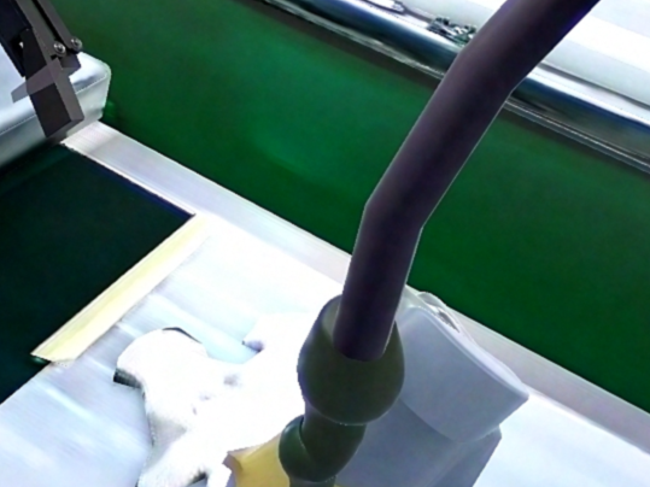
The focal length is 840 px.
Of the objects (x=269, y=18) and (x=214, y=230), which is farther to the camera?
(x=269, y=18)

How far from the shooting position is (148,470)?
0.371m

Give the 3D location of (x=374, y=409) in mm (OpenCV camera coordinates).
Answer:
(9, 30, 157)

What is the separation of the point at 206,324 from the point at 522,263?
23.8cm

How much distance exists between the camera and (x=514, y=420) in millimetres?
462

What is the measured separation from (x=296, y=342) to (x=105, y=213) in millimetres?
151

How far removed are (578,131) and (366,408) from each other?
0.640 metres

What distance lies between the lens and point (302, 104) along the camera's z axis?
0.673 meters

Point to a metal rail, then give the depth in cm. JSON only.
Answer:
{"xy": [603, 402], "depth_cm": 49.1}

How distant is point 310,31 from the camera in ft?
2.561

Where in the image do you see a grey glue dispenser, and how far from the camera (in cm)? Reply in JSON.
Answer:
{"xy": [422, 402], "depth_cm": 17.0}

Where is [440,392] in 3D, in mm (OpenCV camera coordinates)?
(23, 29, 170)

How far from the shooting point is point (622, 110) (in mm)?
721

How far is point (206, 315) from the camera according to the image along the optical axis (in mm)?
461

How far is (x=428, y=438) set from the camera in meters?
0.189

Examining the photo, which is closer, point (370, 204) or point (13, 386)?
point (370, 204)

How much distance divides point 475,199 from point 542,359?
0.162 m

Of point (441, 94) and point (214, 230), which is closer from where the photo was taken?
point (441, 94)

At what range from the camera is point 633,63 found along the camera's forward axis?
2.414 ft
